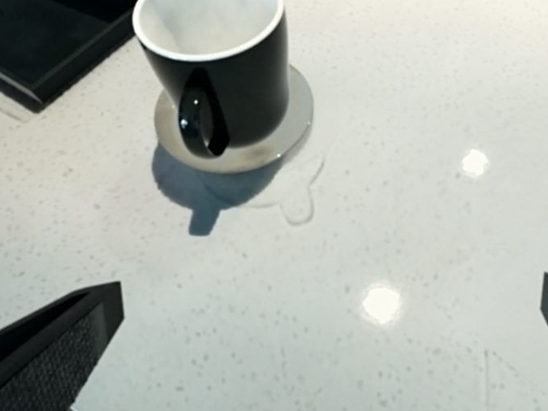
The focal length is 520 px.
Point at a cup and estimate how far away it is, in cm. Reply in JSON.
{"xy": [219, 82], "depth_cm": 29.6}
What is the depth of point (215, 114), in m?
0.321
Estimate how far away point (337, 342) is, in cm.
30.3
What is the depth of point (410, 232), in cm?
33.9
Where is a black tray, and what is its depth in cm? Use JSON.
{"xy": [9, 4], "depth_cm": 45.6}
